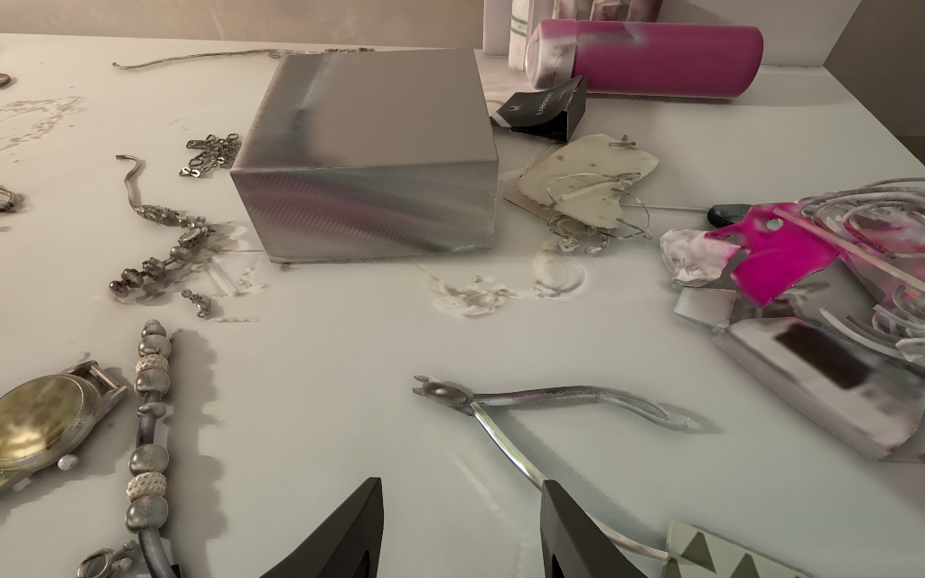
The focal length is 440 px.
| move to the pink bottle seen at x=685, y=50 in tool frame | Right: 15 cm, up: 14 cm, forward: 27 cm |
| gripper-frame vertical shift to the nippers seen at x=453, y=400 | Down: 2 cm |
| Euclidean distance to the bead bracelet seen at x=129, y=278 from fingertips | 20 cm |
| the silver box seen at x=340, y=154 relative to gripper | Left: 6 cm, up: 7 cm, forward: 12 cm |
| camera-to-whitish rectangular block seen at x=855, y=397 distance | 17 cm |
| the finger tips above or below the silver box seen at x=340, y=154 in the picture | Below |
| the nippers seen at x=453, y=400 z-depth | 17 cm |
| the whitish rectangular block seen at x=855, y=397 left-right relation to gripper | Right |
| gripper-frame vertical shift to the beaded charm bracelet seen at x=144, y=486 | Down: 3 cm |
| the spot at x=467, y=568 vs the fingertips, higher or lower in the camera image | Lower |
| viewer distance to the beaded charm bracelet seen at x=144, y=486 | 15 cm |
